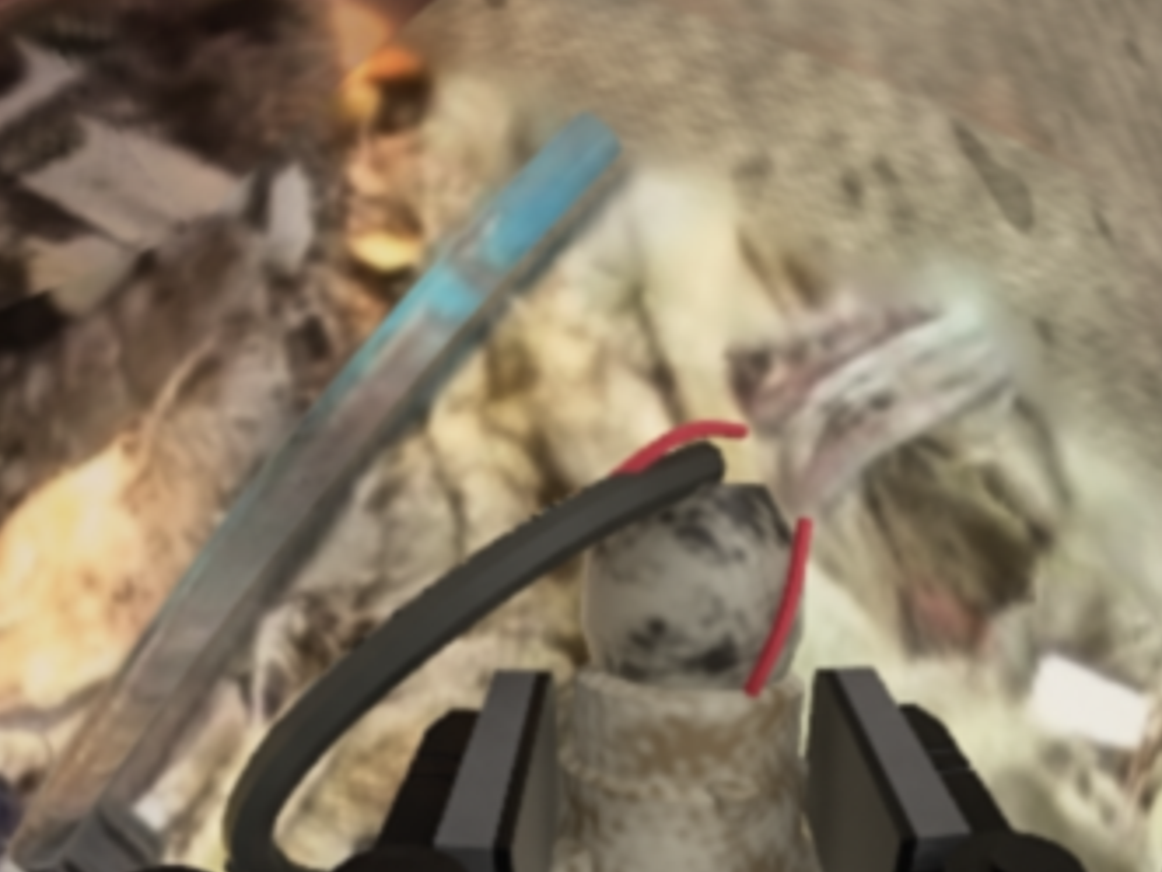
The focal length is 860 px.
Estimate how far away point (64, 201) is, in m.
0.15
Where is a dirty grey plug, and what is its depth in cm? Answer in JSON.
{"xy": [722, 600], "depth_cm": 9.2}
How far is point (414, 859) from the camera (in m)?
0.06
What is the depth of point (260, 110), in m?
0.18
